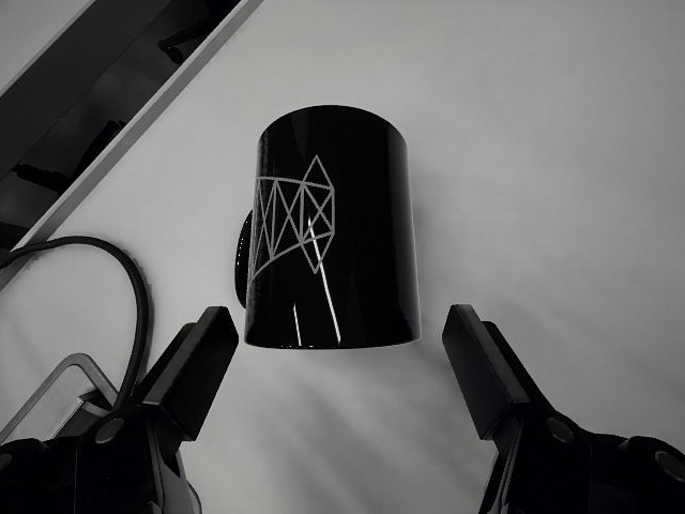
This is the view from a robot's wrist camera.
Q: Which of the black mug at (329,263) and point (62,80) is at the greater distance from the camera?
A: Point (62,80).
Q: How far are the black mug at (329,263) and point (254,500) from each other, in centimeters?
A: 16.4 centimeters.
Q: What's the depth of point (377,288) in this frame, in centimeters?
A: 8.9 centimeters.
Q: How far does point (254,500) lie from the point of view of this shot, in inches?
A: 5.9 inches.
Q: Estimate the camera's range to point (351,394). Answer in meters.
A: 0.153 meters.
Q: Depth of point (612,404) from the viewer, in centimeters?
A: 12.9 centimeters.
